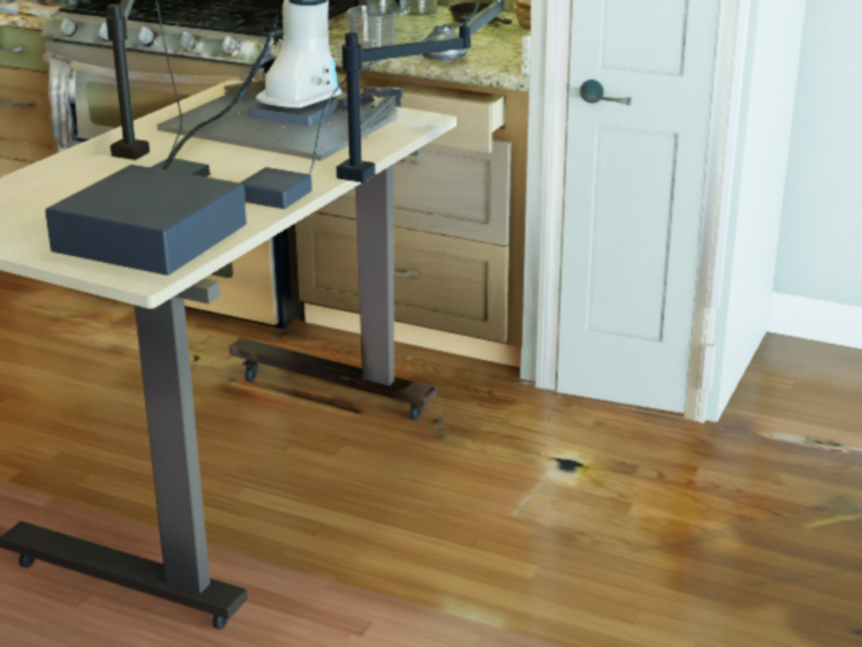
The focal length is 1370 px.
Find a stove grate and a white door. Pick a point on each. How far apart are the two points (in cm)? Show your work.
Stove grate: at (220, 8), depth: about 410.5 cm
White door: at (621, 138), depth: about 351.2 cm
Offset in the image plane: about 121.7 cm
Depth offset = 410.5 - 351.2 = 59.3 cm
Straight-line distance = sqrt(offset in the image plane^2 + depth offset^2) = sqrt(121.7^2 + 59.3^2) = 135.4 cm
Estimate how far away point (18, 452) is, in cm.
363.8
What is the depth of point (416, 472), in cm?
353.8
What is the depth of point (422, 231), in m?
3.892
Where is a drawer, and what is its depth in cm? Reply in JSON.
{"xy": [451, 289], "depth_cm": 393.1}
